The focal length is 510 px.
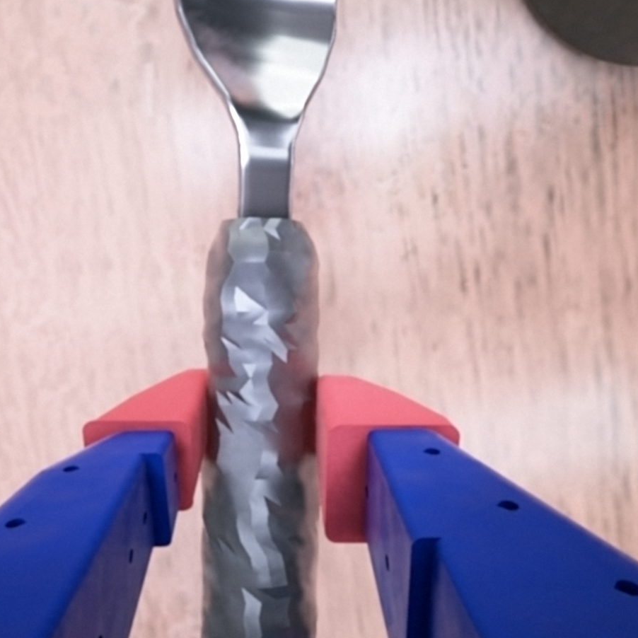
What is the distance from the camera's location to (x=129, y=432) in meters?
0.06

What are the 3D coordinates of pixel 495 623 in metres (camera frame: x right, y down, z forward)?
(0.010, 0.018, 0.031)

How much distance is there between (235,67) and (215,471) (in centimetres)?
6.0

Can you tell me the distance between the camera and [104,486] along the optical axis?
0.159ft

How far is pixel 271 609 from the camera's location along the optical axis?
7.5cm

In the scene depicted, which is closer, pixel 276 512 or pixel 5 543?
pixel 5 543

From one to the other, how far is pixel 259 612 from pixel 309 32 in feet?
0.29

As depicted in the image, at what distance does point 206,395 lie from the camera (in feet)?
0.25

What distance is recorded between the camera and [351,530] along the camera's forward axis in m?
0.06

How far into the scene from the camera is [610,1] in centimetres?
11.7

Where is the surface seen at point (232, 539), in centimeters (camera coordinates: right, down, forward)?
(-1.3, 3.2, 7.3)

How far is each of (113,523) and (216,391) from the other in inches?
1.16

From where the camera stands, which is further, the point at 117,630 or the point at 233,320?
the point at 233,320

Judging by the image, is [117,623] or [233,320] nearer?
[117,623]

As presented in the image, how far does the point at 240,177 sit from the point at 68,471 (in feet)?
0.15

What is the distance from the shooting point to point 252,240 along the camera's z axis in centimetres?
7.1

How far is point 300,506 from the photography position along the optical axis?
76mm

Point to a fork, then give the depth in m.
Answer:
(264, 315), 0.071 m
